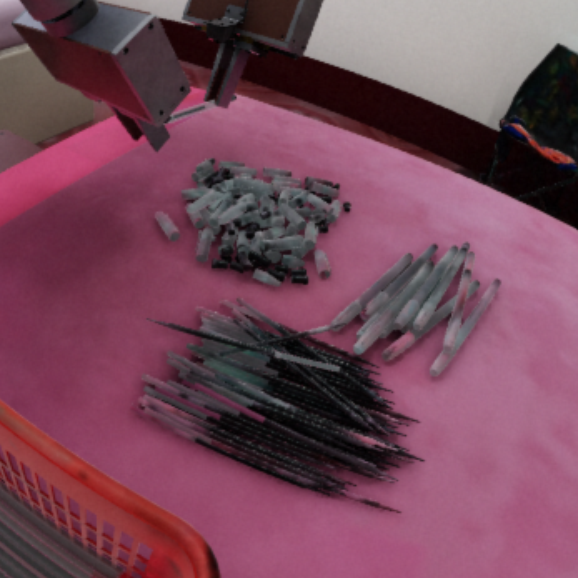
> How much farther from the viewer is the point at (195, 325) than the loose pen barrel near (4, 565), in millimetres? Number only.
181
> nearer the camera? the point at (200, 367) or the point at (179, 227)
point at (200, 367)
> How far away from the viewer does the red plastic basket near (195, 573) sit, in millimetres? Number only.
135
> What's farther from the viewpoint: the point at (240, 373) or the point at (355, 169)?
point at (355, 169)
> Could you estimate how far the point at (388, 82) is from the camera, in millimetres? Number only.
1947
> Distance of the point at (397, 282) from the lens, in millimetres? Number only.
409
